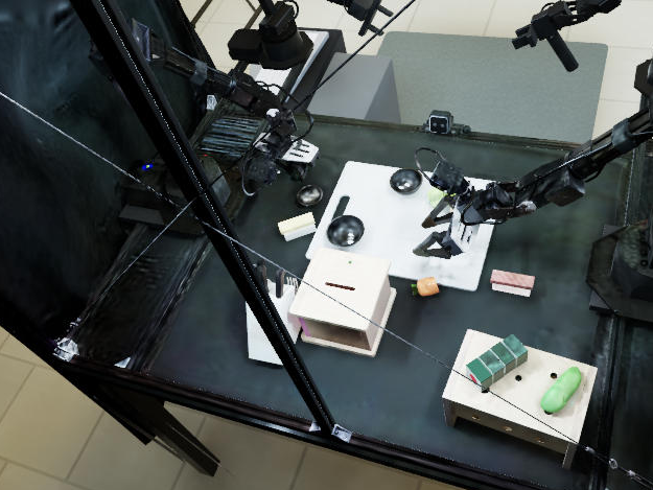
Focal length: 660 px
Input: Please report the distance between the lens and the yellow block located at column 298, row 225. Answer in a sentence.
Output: The camera is 139 centimeters from the yellow block located at column 298, row 225.
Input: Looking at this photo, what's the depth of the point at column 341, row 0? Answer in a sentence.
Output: It's 148 centimeters away.
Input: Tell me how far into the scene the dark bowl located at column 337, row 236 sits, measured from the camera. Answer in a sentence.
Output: The dark bowl located at column 337, row 236 sits about 138 centimeters away.
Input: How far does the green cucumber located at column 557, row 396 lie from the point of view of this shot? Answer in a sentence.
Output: The green cucumber located at column 557, row 396 sits about 95 centimeters away.
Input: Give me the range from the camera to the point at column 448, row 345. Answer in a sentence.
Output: That's 120 centimeters.
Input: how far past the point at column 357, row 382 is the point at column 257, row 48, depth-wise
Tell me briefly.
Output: Something like 56 centimeters.
